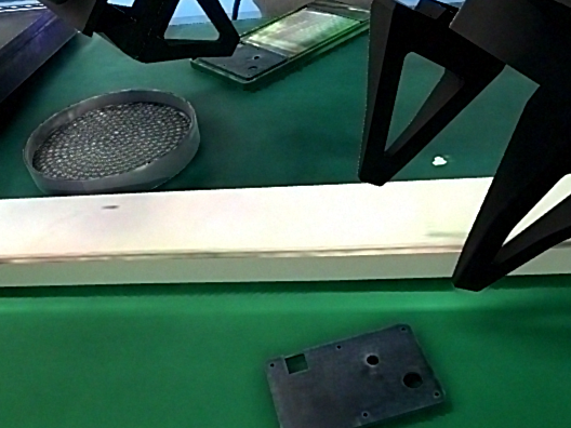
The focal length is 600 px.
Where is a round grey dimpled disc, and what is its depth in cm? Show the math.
Pixel: (159, 128)
Opposite edges: (24, 147), (200, 137)
Size in the image = √((200 - 24)² + (147 - 137)²) = 176 px
Actual size ≈ 12.3 cm
Distance = focal length × actual size / size in the image = 600 × 12.3 / 176 = 41.9 cm
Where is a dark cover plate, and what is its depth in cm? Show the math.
Pixel: (318, 405)
Opposite edges: (274, 405), (428, 361)
Size in the image = √((428 - 274)² + (405 - 361)²) = 160 px
Actual size ≈ 7.0 cm
Distance = focal length × actual size / size in the image = 600 × 7.0 / 160 = 26.2 cm
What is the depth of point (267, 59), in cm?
49.7
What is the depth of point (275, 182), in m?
0.38
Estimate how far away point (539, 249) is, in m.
0.21
